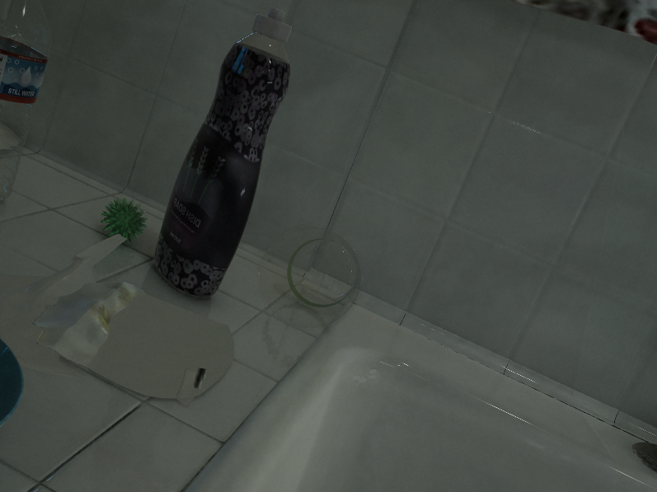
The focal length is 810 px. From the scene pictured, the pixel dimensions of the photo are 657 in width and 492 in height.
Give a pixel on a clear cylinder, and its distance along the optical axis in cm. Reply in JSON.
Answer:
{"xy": [290, 273], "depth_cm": 76.7}

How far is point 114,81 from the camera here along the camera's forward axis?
857 mm

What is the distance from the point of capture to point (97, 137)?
0.87 meters

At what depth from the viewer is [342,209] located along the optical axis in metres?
0.82

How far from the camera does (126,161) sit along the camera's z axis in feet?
2.85

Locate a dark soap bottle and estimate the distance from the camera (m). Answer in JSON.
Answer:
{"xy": [196, 263], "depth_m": 0.662}

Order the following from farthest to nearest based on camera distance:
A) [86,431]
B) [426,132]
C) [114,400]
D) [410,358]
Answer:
1. [426,132]
2. [410,358]
3. [114,400]
4. [86,431]

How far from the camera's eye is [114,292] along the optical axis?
0.60m

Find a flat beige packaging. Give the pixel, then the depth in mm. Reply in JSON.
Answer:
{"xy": [104, 343], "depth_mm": 540}

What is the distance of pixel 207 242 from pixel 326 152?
0.680ft

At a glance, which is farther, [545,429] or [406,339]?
[406,339]

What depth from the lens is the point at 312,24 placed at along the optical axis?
79.4 cm

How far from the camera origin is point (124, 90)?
33.70 inches

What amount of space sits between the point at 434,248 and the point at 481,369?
0.412 ft

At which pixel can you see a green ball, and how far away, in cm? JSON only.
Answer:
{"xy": [130, 220], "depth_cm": 72.0}

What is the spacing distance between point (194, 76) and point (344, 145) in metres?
0.17

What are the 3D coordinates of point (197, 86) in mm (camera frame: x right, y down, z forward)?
(-136, -165, 835)

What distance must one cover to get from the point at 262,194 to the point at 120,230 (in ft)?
0.58

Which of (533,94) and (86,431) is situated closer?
(86,431)

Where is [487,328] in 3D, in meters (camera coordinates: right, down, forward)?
(0.157, 0.081, 0.806)

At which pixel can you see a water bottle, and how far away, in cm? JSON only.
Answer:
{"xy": [5, 115], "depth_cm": 66.4}

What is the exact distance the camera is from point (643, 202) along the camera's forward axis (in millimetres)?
750
